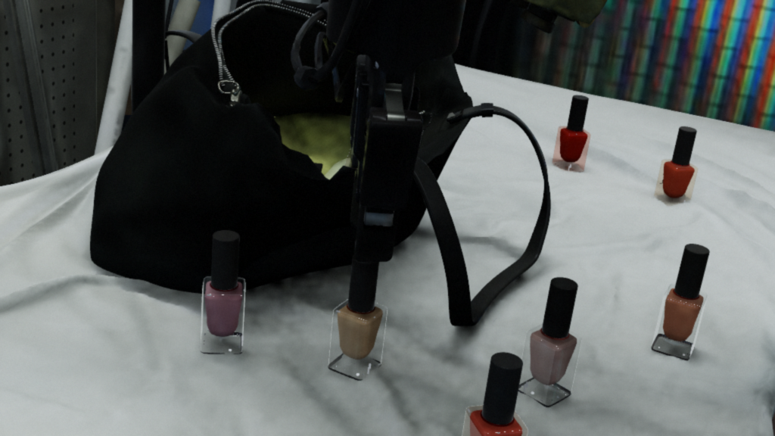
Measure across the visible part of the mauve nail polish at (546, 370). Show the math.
Physical size: about 4.5 cm
Endpoints: (540, 404), (553, 337)
Size in pixels = sqrt((553 - 540)^2 + (404 - 337)^2) = 68 px
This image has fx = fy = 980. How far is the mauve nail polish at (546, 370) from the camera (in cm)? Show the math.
Depth = focal length * physical size / size in pixels = 980 * 4.5 / 68 = 64.9 cm
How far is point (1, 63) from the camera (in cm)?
158.4
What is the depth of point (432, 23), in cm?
52.1
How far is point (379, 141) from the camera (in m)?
0.509
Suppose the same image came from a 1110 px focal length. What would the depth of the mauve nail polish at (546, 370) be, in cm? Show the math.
Depth = focal length * physical size / size in pixels = 1110 * 4.5 / 68 = 73.5 cm
